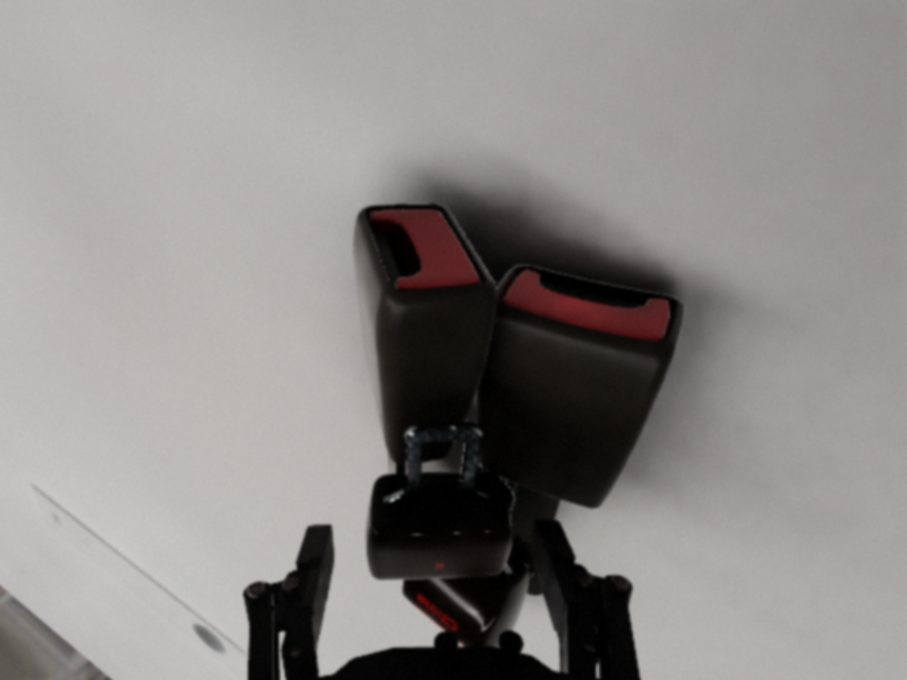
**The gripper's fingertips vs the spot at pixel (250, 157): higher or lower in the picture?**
lower

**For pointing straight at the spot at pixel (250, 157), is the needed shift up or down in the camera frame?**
up

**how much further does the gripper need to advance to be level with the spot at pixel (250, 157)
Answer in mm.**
64 mm

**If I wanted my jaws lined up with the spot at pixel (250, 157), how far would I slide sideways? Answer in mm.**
68 mm left

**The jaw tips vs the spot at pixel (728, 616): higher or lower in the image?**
higher

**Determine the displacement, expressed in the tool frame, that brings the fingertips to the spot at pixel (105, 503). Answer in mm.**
287 mm left, then 165 mm down, then 229 mm forward

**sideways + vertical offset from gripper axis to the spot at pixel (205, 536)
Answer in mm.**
167 mm left, then 144 mm down

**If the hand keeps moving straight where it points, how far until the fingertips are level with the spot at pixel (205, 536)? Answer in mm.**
163 mm

